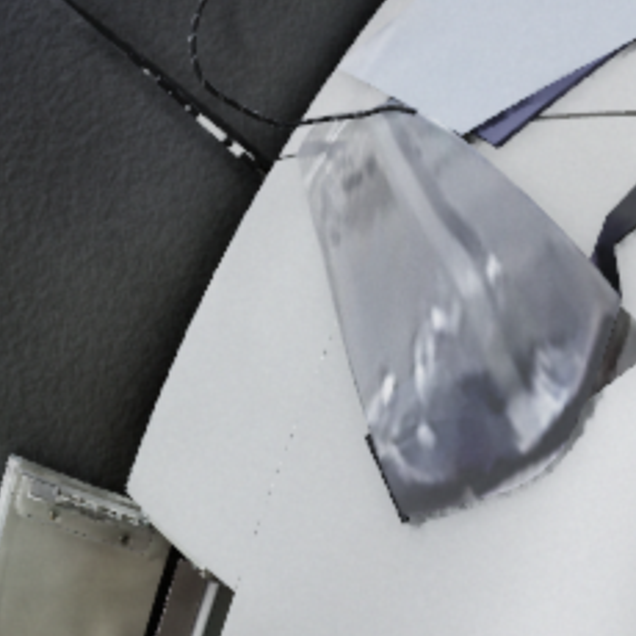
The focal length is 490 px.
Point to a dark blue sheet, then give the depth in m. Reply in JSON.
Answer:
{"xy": [496, 134], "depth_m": 0.287}

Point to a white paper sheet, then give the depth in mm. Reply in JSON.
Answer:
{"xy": [548, 17], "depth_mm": 313}

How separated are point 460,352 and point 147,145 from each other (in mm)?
323

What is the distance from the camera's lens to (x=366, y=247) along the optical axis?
29.3cm

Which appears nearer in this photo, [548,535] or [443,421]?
[548,535]

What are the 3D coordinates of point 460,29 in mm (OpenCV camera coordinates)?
(114, -264, 381)

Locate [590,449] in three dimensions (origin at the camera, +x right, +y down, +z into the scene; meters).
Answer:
(0.109, 0.053, 0.173)

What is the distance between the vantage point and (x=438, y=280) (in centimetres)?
23.9

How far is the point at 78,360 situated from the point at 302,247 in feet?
0.667

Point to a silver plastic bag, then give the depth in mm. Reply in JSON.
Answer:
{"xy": [449, 316], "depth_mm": 224}

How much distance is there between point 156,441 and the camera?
39.1 centimetres

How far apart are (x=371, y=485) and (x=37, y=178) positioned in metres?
0.327

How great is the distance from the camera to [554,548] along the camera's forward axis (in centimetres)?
16.4

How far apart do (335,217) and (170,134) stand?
0.605ft

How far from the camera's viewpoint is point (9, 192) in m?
0.321

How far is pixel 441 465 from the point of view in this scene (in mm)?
200

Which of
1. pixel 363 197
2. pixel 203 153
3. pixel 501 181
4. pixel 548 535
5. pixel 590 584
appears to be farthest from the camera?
pixel 203 153

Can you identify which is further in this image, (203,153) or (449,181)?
(203,153)

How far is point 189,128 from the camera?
16.42 inches

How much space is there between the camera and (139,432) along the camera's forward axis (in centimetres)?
41.4
